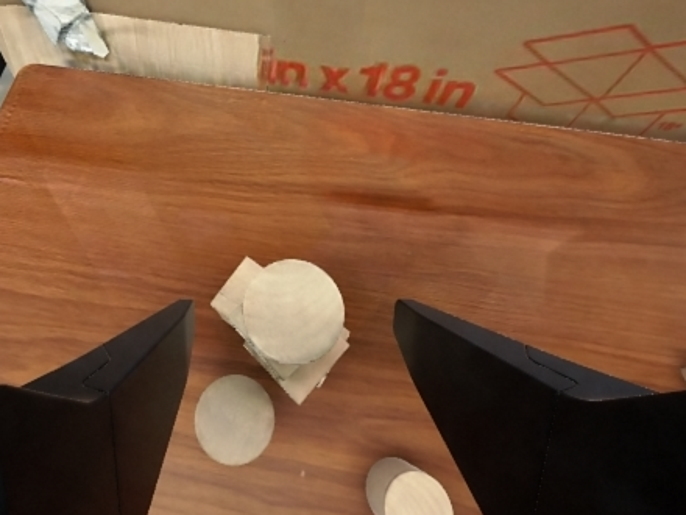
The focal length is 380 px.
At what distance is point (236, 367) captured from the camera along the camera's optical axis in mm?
210

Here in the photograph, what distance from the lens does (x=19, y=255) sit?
0.191 metres

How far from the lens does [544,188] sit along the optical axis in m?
0.288

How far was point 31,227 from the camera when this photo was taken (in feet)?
0.643

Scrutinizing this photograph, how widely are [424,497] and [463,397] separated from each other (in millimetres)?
125

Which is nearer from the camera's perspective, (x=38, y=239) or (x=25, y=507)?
(x=25, y=507)

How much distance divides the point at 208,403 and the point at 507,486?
10.7 centimetres

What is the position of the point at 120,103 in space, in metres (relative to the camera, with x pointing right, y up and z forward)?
(-0.163, 0.111, 0.230)

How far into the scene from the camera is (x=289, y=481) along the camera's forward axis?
205mm

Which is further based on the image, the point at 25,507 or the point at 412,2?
the point at 412,2

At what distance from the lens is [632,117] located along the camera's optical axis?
0.331 metres

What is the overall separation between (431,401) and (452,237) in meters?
0.174

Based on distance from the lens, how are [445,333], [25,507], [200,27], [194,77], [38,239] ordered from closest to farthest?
[25,507], [445,333], [38,239], [200,27], [194,77]

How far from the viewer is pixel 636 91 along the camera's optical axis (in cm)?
31.0

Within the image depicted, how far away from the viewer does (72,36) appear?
0.740 feet

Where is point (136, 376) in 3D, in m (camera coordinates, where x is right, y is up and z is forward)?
(-0.037, -0.020, 0.061)

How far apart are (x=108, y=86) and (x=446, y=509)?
1.031 feet
